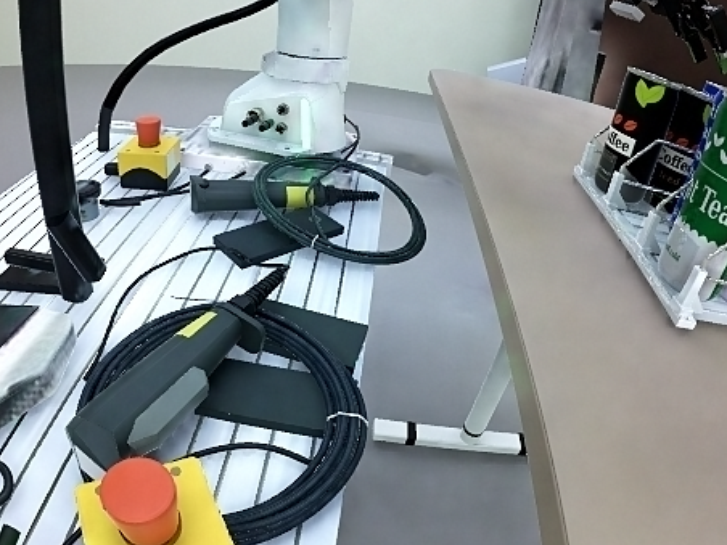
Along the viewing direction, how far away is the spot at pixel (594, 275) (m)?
Maybe 0.320m.
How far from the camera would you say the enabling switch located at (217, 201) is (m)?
I'd estimate 0.605m.
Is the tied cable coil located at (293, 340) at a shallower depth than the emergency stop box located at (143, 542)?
No
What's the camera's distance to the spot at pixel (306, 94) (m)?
0.690m from the camera.
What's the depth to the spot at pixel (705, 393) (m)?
About 0.235m.
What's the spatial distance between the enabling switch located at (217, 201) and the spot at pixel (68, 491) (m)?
About 0.402m, straight-line.
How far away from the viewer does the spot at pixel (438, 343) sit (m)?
1.624m or so.
